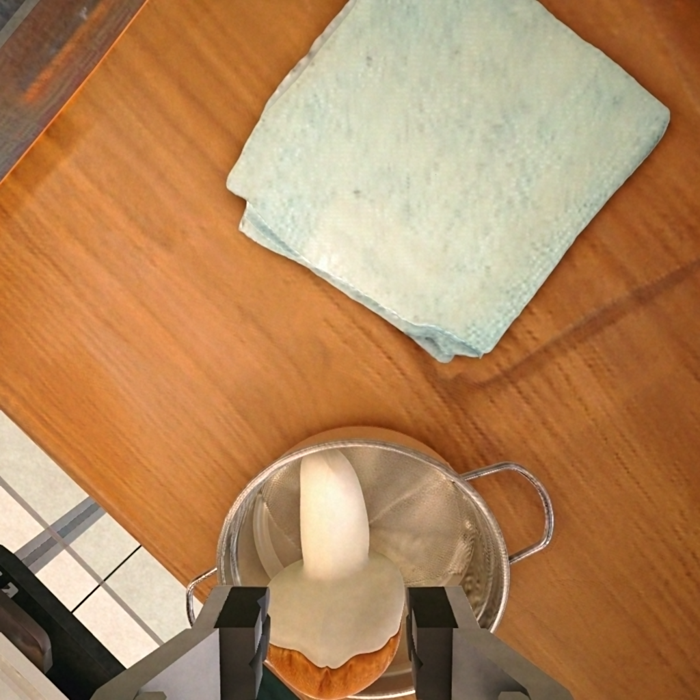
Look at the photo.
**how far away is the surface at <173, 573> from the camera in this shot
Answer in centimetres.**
17.8

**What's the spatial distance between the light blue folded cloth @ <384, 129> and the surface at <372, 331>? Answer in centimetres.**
6.9

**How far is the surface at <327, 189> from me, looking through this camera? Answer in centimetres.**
13.8

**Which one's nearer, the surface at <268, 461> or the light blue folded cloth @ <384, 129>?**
light blue folded cloth @ <384, 129>

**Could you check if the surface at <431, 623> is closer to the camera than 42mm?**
no

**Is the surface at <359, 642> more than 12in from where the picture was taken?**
no

